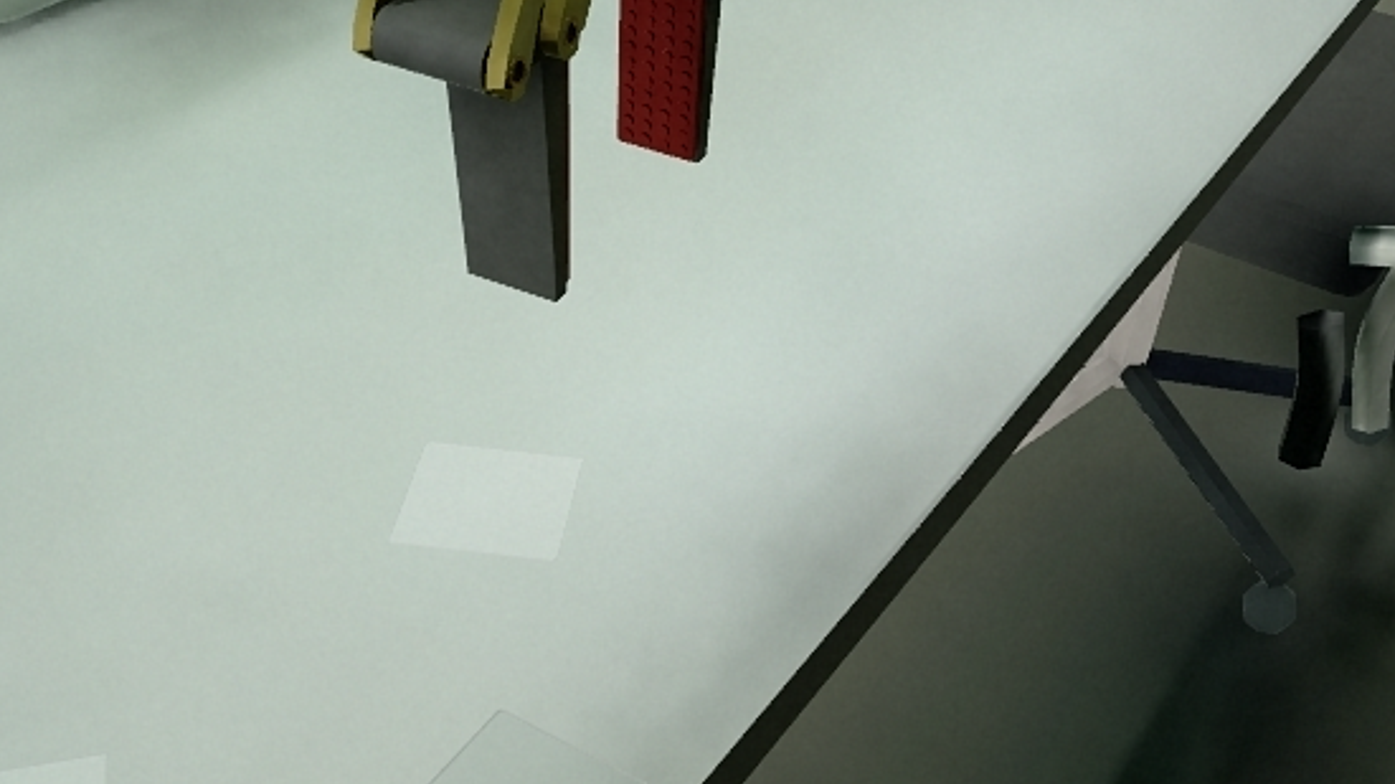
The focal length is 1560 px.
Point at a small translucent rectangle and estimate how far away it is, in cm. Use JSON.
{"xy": [528, 498], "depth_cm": 49.0}
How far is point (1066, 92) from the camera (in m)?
0.72
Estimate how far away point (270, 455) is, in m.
0.50
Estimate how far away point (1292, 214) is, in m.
1.23
